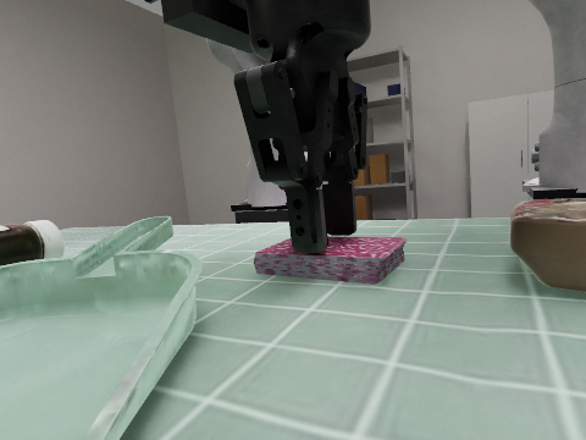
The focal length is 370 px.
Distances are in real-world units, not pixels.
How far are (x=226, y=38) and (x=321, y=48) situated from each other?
8.5cm

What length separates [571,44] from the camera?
47.3 centimetres

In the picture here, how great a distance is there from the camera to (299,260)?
233 millimetres

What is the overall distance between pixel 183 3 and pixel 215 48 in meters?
0.535

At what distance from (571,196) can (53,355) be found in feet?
1.861

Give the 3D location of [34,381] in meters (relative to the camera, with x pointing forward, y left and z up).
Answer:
(0.132, 0.091, -0.057)

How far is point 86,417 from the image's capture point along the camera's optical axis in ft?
0.355

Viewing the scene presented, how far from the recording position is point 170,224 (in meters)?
0.264

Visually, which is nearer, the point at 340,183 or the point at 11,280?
the point at 11,280

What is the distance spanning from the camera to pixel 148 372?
113 millimetres

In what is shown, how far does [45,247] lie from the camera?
1.126 ft

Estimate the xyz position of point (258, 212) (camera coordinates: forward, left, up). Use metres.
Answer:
(0.695, 0.065, 0.015)

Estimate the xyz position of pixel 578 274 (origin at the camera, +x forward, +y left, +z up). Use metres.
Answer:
(0.164, -0.124, -0.024)

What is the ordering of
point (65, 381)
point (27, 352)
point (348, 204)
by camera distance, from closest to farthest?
point (65, 381) → point (27, 352) → point (348, 204)

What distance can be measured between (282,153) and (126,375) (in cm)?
15.1

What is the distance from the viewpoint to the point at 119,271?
198 mm

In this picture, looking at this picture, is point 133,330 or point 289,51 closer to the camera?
point 133,330

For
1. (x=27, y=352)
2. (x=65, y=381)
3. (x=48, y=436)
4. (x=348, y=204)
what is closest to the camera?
(x=48, y=436)

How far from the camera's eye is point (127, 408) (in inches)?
3.93

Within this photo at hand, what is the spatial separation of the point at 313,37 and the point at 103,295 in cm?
18.2

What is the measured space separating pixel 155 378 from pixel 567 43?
600mm

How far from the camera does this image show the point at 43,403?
0.118 metres

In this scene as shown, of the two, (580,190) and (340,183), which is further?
(580,190)
